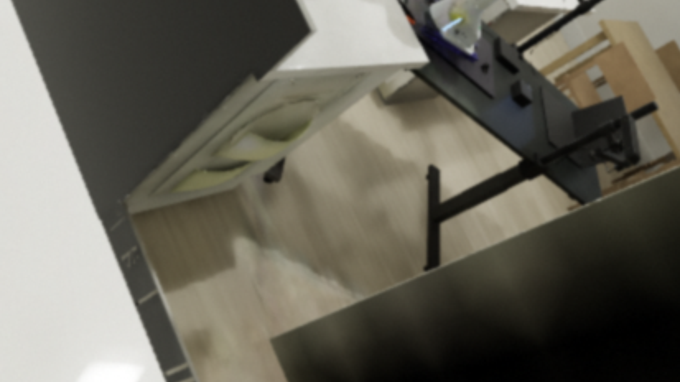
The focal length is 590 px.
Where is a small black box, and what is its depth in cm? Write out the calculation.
Position in the image: (503, 51)
Opposite edges: (493, 44), (520, 67)
Size in pixels = sqrt((520 - 493)**2 + (67 - 44)**2) = 35 px
Physical size ~ 14.0 cm
Distance from the camera = focal length * physical size / size in pixels = 590 * 14.0 / 35 = 236.0 cm
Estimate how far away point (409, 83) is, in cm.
299.5
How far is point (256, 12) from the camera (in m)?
1.25
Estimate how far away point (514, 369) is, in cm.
100.3
